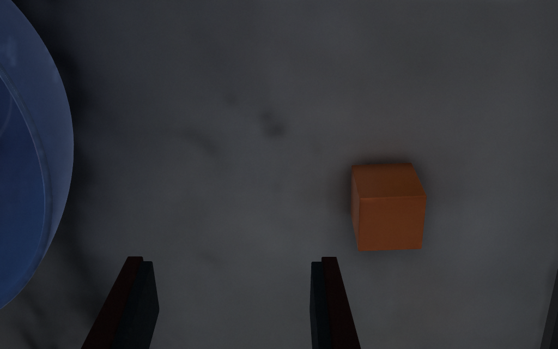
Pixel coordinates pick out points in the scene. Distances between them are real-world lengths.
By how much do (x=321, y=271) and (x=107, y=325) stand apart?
0.058 meters

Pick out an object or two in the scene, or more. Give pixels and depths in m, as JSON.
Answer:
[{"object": "orange cube", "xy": [394, 190], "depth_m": 0.224}]

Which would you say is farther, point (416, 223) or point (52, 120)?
point (416, 223)

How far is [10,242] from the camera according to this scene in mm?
218

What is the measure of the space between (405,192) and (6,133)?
0.567ft

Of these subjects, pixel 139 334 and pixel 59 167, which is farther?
pixel 59 167

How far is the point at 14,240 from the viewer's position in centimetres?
21.7

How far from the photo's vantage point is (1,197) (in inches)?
9.19

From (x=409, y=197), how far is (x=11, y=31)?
0.155 meters

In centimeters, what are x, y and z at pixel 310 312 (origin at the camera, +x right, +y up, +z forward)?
(0.9, -4.0, 15.6)

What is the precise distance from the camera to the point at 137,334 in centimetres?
13.7

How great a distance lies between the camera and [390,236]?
229 millimetres

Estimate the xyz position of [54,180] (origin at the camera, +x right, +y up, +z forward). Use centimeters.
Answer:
(-6.9, -0.2, 16.5)

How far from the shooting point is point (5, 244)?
21.9 centimetres

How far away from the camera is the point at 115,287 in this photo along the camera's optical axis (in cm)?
14.2

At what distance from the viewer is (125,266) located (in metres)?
0.150

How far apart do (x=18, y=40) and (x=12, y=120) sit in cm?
8.1

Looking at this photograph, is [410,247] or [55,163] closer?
[55,163]
